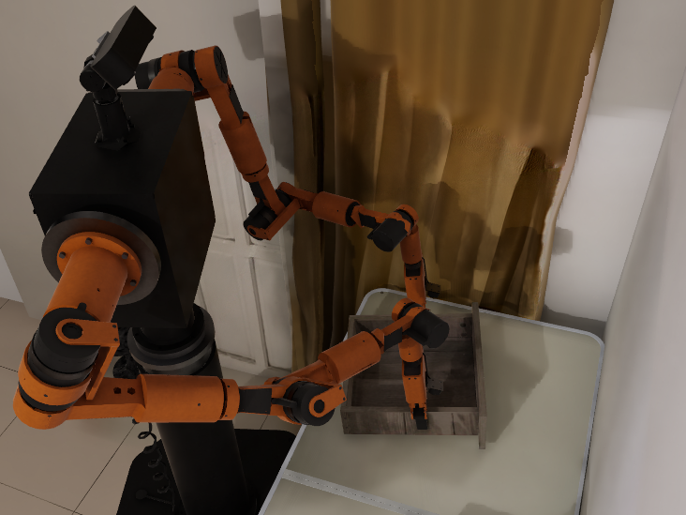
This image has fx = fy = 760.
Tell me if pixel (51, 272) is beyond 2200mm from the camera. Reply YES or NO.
NO
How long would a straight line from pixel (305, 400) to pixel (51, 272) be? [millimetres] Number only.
413
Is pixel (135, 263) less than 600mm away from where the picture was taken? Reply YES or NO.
NO
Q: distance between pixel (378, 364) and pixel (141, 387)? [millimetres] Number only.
827
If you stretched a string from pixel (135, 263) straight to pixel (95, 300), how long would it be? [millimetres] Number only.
98
